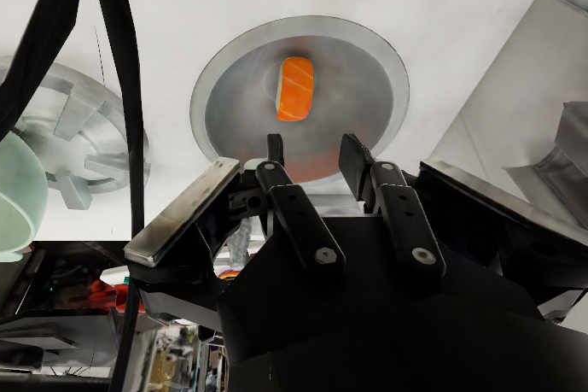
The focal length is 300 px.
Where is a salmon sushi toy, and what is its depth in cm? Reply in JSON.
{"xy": [302, 90], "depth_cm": 24.2}
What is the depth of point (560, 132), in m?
0.136
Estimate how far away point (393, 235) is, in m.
0.086
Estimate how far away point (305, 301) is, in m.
0.072
